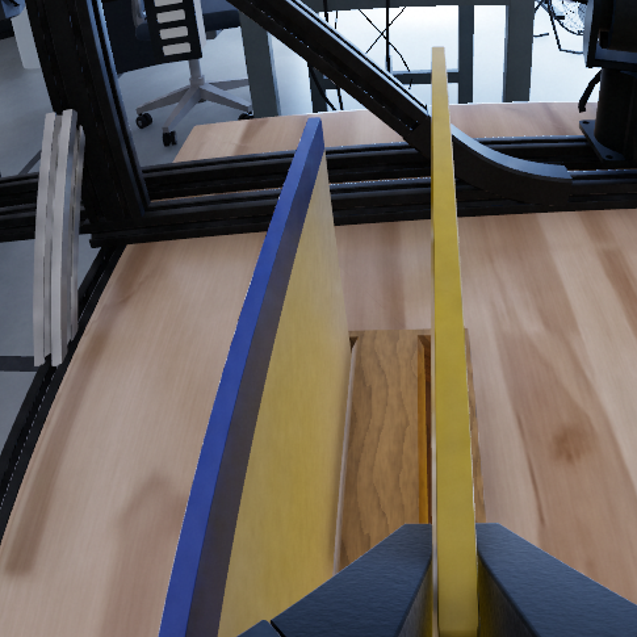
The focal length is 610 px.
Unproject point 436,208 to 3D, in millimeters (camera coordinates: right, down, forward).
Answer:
(20, -18, 99)

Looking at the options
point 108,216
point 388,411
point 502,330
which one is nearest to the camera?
point 388,411

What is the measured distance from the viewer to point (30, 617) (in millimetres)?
209

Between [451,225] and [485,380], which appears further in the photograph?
[485,380]

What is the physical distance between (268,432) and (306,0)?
1299mm

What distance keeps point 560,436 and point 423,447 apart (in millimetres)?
71

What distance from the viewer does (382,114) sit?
1.078ft

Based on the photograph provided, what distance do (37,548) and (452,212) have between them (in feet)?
0.755

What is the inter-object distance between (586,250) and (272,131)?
0.947 ft

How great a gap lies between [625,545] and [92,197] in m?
0.359

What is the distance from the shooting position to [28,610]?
0.695 ft

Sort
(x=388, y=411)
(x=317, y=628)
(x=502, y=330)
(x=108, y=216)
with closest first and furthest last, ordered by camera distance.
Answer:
(x=317, y=628), (x=388, y=411), (x=502, y=330), (x=108, y=216)

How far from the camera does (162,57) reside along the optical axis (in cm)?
144.1

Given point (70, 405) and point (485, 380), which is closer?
point (485, 380)

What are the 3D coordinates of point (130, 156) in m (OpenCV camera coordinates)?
(-0.122, -0.100, 0.370)

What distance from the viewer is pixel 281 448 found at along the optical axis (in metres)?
0.131

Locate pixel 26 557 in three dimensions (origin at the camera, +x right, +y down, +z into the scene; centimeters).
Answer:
(-12.8, 10.1, 23.1)

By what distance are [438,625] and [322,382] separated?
0.441ft

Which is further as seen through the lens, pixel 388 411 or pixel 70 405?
pixel 70 405

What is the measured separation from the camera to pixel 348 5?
47.57 inches

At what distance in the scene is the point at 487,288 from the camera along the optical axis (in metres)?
0.318

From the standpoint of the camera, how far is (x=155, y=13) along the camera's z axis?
4.474 ft

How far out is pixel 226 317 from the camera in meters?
0.329
